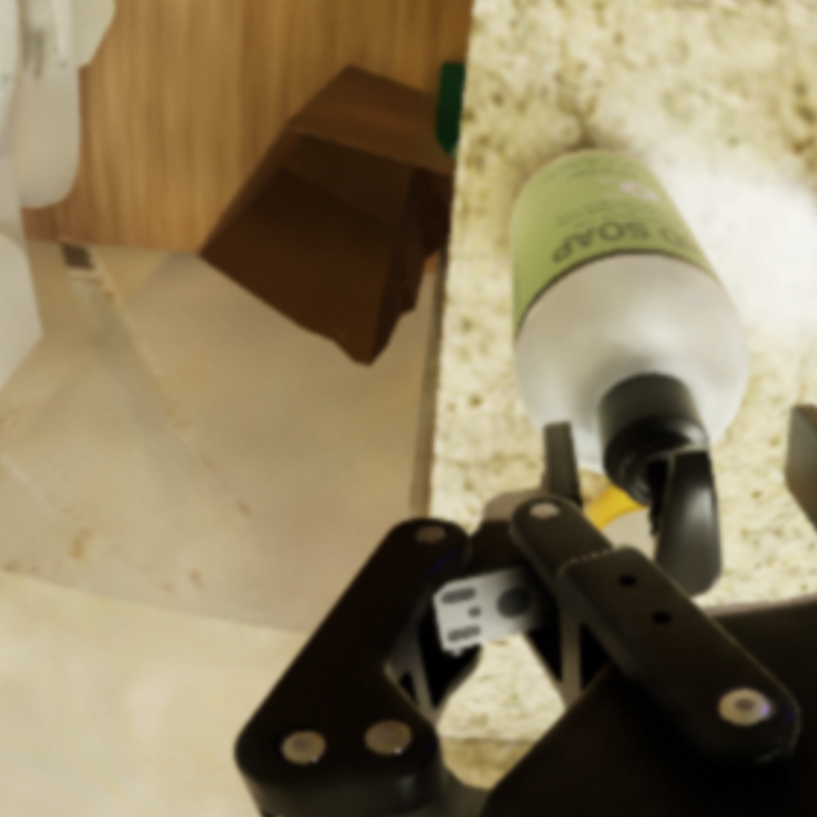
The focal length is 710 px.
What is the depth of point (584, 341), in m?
0.173
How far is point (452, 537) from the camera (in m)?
0.110
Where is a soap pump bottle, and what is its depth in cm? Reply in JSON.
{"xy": [587, 311], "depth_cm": 17.5}
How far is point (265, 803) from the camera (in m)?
0.065
